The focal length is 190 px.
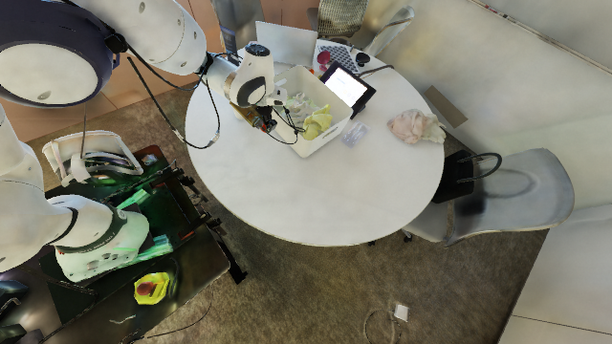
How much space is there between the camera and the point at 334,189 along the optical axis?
2.856ft

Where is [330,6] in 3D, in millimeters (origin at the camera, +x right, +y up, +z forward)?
(210, 1432, 1681)

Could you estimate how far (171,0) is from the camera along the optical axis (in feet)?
0.944

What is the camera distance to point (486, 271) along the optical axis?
1527 mm

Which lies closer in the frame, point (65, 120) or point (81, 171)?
point (81, 171)

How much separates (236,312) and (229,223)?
1.841 feet

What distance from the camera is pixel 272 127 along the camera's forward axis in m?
0.760

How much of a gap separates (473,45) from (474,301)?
2018mm

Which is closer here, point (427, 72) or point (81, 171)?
point (81, 171)

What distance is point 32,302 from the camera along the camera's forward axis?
55.9cm

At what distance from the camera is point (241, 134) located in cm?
93.5

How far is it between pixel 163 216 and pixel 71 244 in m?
0.249

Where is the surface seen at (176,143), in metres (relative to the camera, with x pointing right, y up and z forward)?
(-1.104, 0.240, 1.660)

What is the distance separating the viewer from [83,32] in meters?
0.201

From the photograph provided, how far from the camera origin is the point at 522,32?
4.597 feet

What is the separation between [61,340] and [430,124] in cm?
162.3

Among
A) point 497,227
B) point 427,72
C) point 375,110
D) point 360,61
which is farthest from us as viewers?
point 427,72
